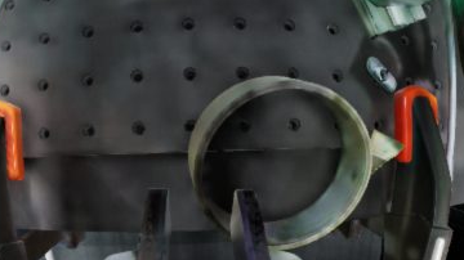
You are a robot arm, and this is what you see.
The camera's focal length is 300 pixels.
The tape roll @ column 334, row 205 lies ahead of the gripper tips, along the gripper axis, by 2.1 cm.
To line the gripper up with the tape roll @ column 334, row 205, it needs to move 6.9 cm right.
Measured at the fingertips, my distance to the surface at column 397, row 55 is 14.0 cm.
